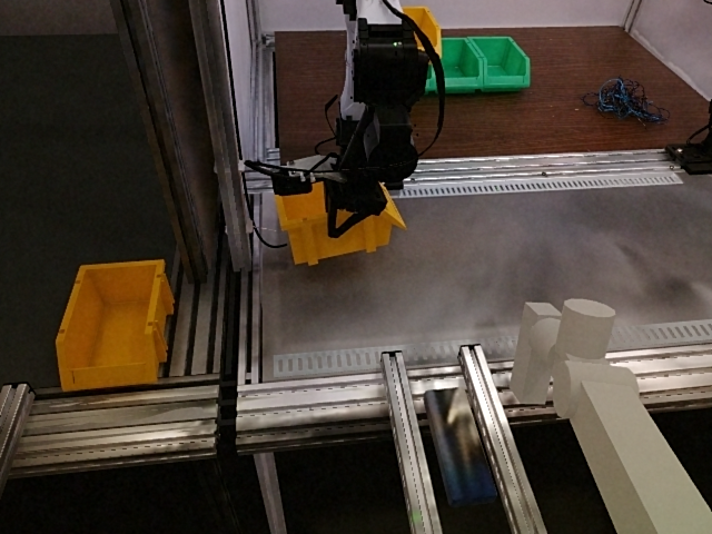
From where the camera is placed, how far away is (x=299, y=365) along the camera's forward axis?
773 millimetres

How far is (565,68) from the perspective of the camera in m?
1.497

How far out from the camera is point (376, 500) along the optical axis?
1393mm

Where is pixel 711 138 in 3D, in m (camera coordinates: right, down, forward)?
(0.761, -0.275, 1.153)

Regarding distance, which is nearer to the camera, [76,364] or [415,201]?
[76,364]

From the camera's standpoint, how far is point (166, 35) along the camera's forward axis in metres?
0.677

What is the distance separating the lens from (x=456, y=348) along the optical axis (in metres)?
0.802

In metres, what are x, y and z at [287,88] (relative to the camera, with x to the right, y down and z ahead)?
(-0.173, -0.452, 1.363)

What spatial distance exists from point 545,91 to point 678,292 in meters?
0.702

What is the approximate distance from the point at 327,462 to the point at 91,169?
93.5 centimetres

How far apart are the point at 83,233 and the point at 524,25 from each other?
1.478m

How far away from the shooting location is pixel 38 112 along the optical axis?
4.074ft

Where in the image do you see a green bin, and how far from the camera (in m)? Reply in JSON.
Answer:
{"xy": [504, 60], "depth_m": 1.460}

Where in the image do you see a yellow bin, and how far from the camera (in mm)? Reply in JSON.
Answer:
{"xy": [108, 355], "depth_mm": 771}

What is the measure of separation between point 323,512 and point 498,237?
33.50 inches

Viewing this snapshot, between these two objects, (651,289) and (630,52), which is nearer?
(651,289)

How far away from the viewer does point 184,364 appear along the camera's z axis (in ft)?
2.521

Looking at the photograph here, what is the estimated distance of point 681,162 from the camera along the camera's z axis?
1153mm

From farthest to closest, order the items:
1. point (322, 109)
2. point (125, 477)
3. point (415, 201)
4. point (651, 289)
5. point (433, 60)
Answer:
point (125, 477), point (322, 109), point (415, 201), point (651, 289), point (433, 60)
